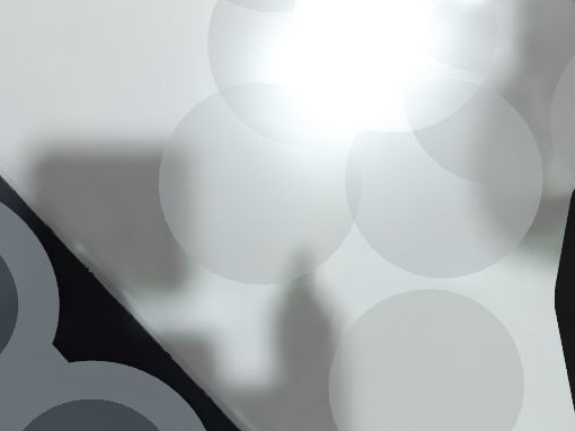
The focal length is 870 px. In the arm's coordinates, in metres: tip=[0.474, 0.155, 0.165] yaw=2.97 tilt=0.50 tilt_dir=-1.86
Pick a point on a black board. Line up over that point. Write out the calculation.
Black board: at (114, 334)
Spot straight below the gripper: (264, 186)
Offset right in the image ≈ -0.046 m
Offset up in the image ≈ -0.045 m
Image right, in the arm's axes = (cos(yaw), sin(yaw)) = (cos(2.97), sin(2.97)) = (-0.985, 0.171)
Image up, in the arm's axes = (-sin(yaw), cos(yaw)) = (-0.171, -0.985)
Move = offset right * image right + offset up * image up = -0.046 * (-0.985, 0.171) + (-0.045) * (-0.171, -0.985) = (0.053, 0.036) m
Goal = tip + move = (0.474, 0.155) + (0.053, 0.036) = (0.527, 0.191) m
Length of the move = sqrt(0.053^2 + 0.036^2) = 0.064 m
Lined up before the move (within 0.02 m)? 0.064 >= 0.02, so no
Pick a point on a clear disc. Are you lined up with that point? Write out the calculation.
Clear disc: at (539, 131)
Spot straight below the gripper: (264, 186)
Offset right in the image ≈ 0.085 m
Offset up in the image ≈ 0.017 m
Image right, in the arm's axes = (cos(yaw), sin(yaw)) = (cos(2.97), sin(2.97)) = (-0.985, 0.171)
Image up, in the arm's axes = (-sin(yaw), cos(yaw)) = (-0.171, -0.985)
Move = offset right * image right + offset up * image up = 0.085 * (-0.985, 0.171) + 0.017 * (-0.171, -0.985) = (-0.087, -0.002) m
Goal = tip + move = (0.474, 0.155) + (-0.087, -0.002) = (0.387, 0.153) m
Length of the move = sqrt((-0.087)^2 + (-0.002)^2) = 0.087 m
Lined up (within 0.02 m)? 0.087 >= 0.02, so no
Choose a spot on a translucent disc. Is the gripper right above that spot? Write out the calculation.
Translucent disc: at (440, 363)
Spot straight below the gripper: (264, 186)
Offset right in the image ≈ 0.055 m
Offset up in the image ≈ -0.055 m
Image right, in the arm's axes = (cos(yaw), sin(yaw)) = (cos(2.97), sin(2.97)) = (-0.985, 0.171)
Image up, in the arm's axes = (-sin(yaw), cos(yaw)) = (-0.171, -0.985)
Move = offset right * image right + offset up * image up = 0.055 * (-0.985, 0.171) + (-0.055) * (-0.171, -0.985) = (-0.045, 0.064) m
Goal = tip + move = (0.474, 0.155) + (-0.045, 0.064) = (0.429, 0.219) m
Length of the move = sqrt((-0.045)^2 + 0.064^2) = 0.078 m
Lined up (within 0.02 m)? 0.078 >= 0.02, so no
